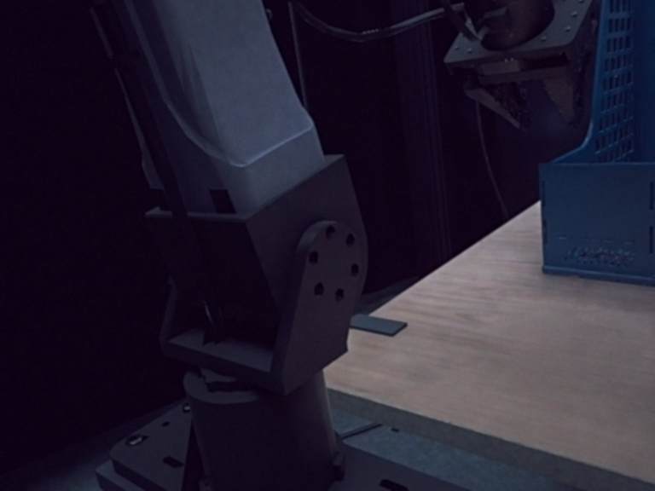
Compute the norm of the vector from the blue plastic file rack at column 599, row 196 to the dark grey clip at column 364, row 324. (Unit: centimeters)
Around 21.1 centimetres, point to point.
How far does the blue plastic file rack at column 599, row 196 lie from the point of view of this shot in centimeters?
45.8 centimetres, roughly.
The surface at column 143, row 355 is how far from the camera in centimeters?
126.6 centimetres, roughly.
